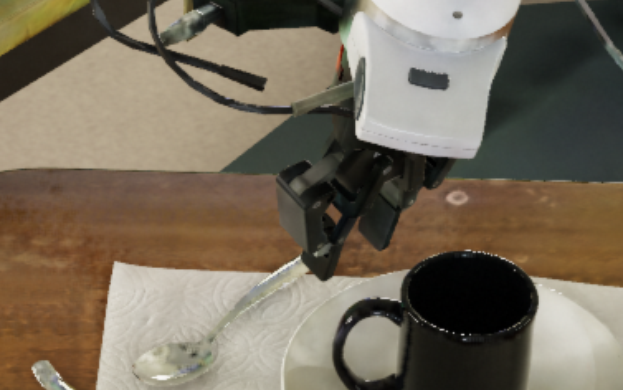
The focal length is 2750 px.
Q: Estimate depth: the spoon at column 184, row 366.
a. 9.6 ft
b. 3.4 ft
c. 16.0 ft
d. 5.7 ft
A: d. 5.7 ft
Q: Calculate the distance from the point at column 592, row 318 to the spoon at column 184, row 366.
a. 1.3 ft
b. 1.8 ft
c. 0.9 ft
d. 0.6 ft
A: c. 0.9 ft
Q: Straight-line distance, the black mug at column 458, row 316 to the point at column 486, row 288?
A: 0.1 ft
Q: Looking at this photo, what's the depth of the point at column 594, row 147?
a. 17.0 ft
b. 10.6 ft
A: b. 10.6 ft
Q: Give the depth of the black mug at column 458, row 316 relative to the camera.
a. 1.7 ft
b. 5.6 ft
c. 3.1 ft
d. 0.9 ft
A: b. 5.6 ft
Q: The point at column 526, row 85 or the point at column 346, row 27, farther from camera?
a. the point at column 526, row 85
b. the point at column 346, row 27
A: a. the point at column 526, row 85
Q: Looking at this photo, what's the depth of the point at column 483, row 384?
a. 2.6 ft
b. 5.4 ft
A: b. 5.4 ft
